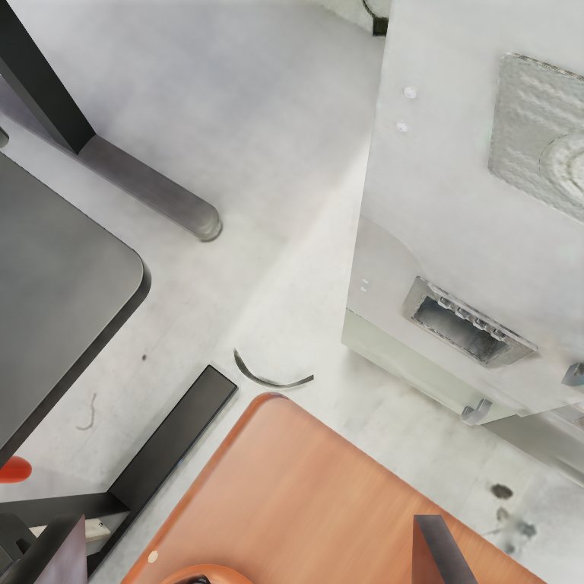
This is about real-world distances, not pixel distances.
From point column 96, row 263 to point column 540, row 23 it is 24.6 cm.
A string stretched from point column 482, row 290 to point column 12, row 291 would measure 34.0 cm.
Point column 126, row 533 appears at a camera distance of 94.2 cm.
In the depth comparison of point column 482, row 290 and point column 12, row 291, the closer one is point column 12, row 291.
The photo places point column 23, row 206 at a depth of 33.4 cm.
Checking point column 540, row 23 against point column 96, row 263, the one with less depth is point column 540, row 23.
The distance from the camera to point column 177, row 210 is 109.7 cm.
